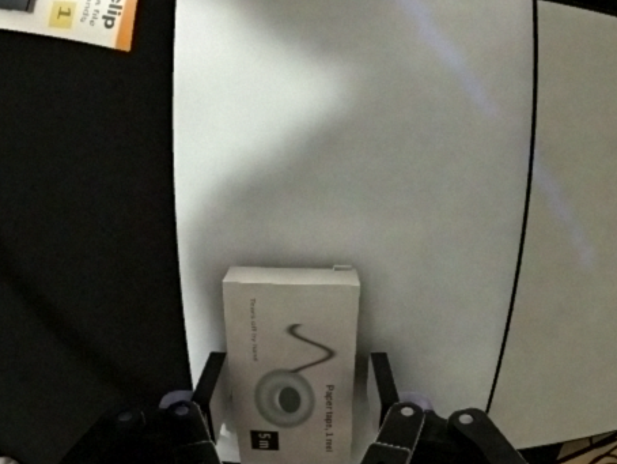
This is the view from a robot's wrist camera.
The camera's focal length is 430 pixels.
How far is the small white box near 302,329 away from point 591,376? Tell me briefly.
Answer:
~15.2 cm
Which is further into the scene, the small white box near 302,329 or point 431,383? Tell me briefly.
Answer:
The more distant is point 431,383.
is point 534,197 further away than 40 cm from cam
Answer:
No
What is the depth value of point 591,376? Tell me briefly.
Answer:
17.9 cm or so.
What's the as-the-crow-flies distance from point 188,244 to point 517,221? Tell me briefly.
Answer:
approx 13.1 cm
i need the depth for point 46,21
Tell me briefly.
Answer:
It's about 15.2 cm away.
Point 242,237 — depth? Tell me briefly.
Answer:
Maybe 16.2 cm.
